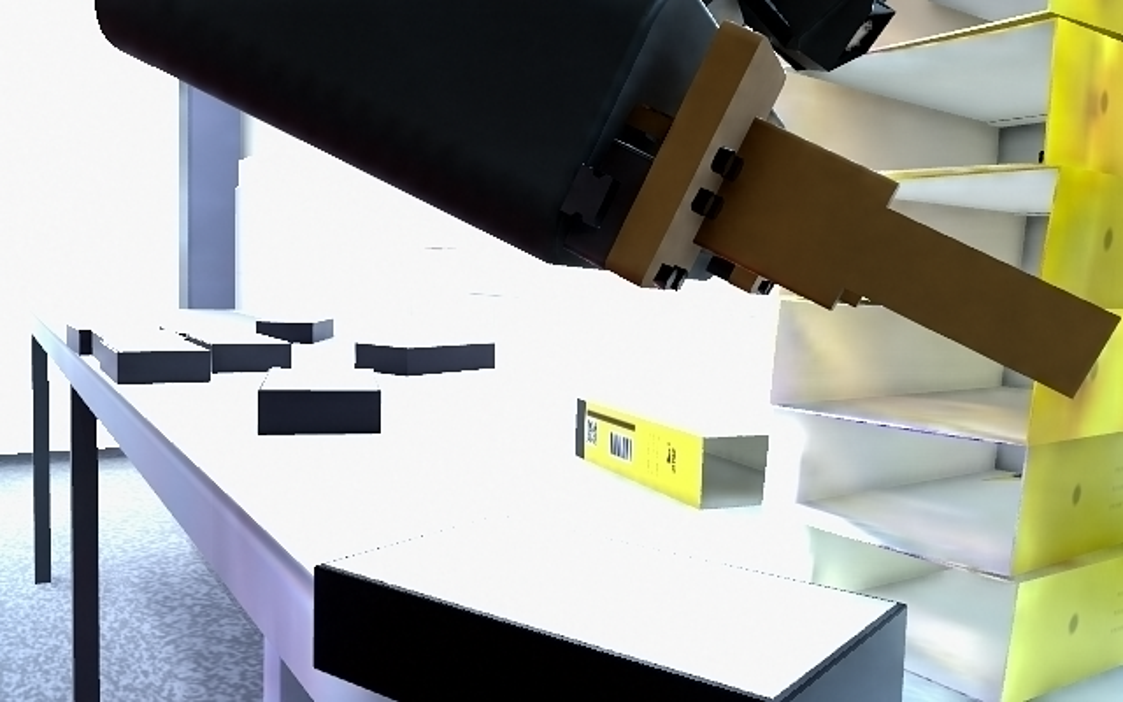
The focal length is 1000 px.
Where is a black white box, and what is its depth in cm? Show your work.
Pixel: (343, 390)
Edges: (258, 401), (382, 401)
Span in the image = 382 - 258 = 124 px
Physical span: about 9.9 cm
Distance from the camera = focal length * physical span / span in the image = 1000 * 9.9 / 124 = 79.8 cm
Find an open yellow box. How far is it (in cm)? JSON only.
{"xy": [671, 434], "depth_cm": 63.1}
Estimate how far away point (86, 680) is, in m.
1.628
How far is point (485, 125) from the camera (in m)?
0.140
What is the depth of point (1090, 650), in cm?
35.9
